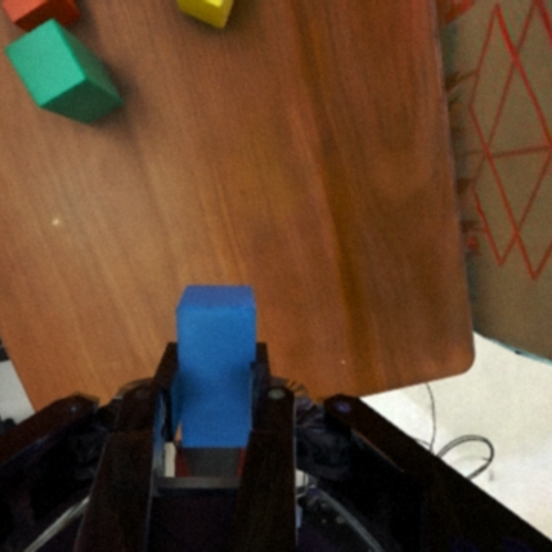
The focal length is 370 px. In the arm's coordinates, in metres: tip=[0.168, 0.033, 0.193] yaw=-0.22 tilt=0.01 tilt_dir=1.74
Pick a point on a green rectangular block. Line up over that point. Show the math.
Green rectangular block: pixel (66, 86)
Spot straight below the gripper: (227, 289)
Gap right in the picture ≈ -0.074 m
Gap up in the picture ≈ 0.119 m
Picture right, in the arm's axes = (cos(yaw), sin(yaw)) = (cos(-0.22), sin(-0.22)) = (0.976, -0.218)
Picture up, in the arm's axes = (-sin(yaw), cos(yaw)) = (0.218, 0.976)
Move = gap right × picture right + gap up × picture up = -0.074 × (0.976, -0.218) + 0.119 × (0.218, 0.976) = (-0.046, 0.132) m
New position = tip + move = (0.168, 0.033) + (-0.046, 0.132) = (0.122, 0.165) m
Length of the move = √((-0.046)² + 0.132²) = 0.140 m
Lined up before moving (within 0.02 m)? 0.140 ≥ 0.02, so no
